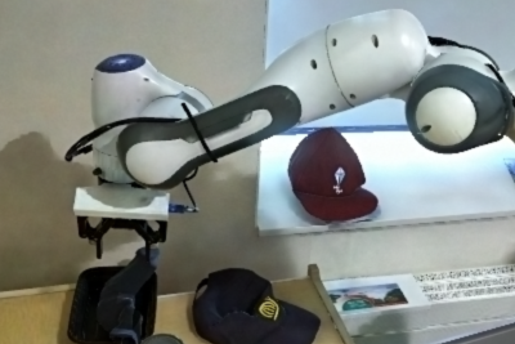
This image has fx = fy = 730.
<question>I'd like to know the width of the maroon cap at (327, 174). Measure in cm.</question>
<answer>The maroon cap at (327, 174): about 17 cm.</answer>
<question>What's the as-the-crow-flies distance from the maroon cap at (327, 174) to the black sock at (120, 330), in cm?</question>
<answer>~62 cm</answer>
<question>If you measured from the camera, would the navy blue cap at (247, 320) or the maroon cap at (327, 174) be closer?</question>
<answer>Should be the navy blue cap.</answer>
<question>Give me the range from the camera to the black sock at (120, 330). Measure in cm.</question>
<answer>Looks like 124 cm.</answer>
